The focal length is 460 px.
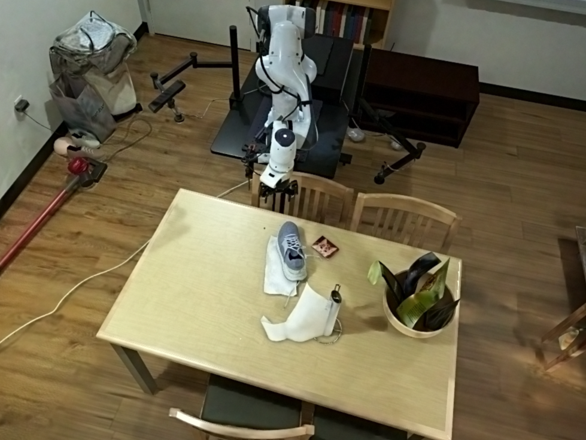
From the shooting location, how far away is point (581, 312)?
224.9cm

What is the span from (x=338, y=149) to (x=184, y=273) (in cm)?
92.7

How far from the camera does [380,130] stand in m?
3.531

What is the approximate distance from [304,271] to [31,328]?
5.328ft

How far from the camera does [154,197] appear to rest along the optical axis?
3.058 metres

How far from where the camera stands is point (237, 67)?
2.237 metres

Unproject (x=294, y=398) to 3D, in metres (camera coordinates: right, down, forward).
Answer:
(0.008, 0.742, 1.905)

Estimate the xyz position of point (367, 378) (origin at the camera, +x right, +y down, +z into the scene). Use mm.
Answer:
(268, 565, 1642)

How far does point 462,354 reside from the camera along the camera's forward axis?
2.514 metres

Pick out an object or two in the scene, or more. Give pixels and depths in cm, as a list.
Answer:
- grey sneaker (291,236): 190.0 cm
- chair (312,184): 208.2 cm
- white paper towel roll (305,319): 161.7 cm

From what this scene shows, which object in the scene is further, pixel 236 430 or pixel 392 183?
pixel 392 183

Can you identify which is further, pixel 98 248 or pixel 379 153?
pixel 379 153

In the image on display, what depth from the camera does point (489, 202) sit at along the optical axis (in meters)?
3.182

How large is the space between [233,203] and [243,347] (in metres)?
0.681

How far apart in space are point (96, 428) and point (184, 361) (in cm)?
91.8

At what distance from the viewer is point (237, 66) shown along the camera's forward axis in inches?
87.63

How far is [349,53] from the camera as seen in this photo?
2533mm
